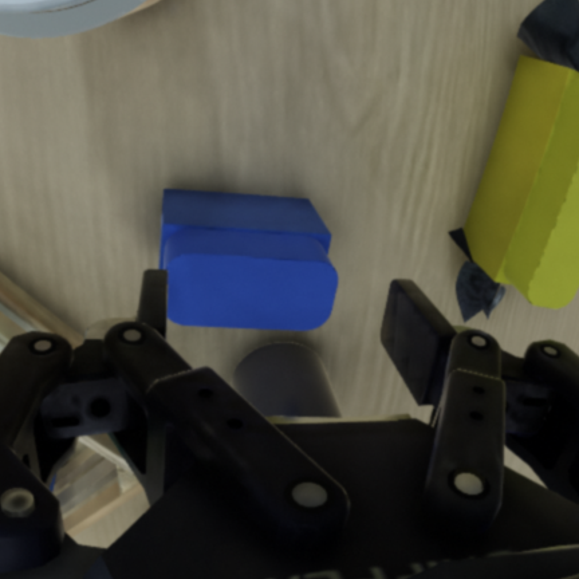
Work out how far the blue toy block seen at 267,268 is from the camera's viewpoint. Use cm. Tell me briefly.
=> Maybe 18.9 cm.
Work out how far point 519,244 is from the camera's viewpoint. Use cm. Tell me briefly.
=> Maybe 22.5 cm.
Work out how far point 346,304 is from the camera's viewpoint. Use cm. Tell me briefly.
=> Maybe 27.4 cm.
